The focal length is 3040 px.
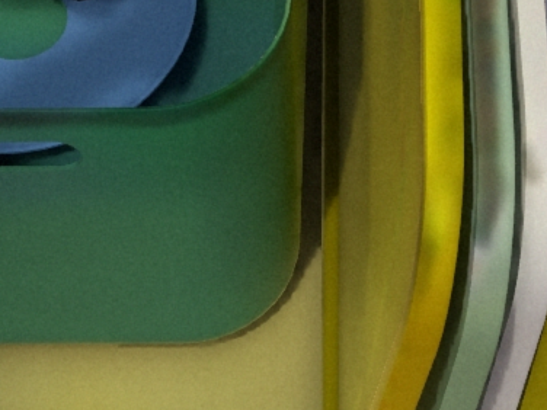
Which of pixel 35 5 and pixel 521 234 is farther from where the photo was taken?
pixel 35 5

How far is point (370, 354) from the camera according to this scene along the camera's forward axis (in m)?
1.127

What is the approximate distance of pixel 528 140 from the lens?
1010mm

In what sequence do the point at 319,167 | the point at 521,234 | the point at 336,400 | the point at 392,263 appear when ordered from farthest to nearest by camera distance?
the point at 319,167 → the point at 336,400 → the point at 392,263 → the point at 521,234

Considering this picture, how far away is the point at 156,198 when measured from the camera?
3.673 feet

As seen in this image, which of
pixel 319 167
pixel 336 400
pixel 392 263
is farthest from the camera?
pixel 319 167

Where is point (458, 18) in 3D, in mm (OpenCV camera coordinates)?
(63, -64, 1038)

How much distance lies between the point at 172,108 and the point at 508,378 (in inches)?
5.94

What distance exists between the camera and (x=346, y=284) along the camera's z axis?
1205 mm

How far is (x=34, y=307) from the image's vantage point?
120.2 centimetres

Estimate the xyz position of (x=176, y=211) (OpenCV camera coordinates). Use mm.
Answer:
(-36, 2, 1129)

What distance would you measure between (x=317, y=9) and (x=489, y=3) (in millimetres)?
296

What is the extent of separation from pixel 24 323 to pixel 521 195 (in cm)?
27.6

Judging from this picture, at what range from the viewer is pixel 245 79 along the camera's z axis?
1.069m

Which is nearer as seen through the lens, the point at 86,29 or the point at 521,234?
the point at 521,234

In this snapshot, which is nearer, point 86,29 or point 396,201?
point 396,201

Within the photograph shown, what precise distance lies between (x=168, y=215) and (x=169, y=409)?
0.400 ft

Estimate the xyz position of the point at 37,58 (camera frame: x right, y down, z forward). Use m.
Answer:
(-0.102, -0.063, 1.317)

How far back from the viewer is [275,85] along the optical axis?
3.596 feet

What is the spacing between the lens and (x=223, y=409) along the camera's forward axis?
1.224 metres

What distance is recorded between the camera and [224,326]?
1220mm

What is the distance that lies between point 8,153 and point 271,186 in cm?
16.7

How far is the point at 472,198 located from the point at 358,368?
0.433ft
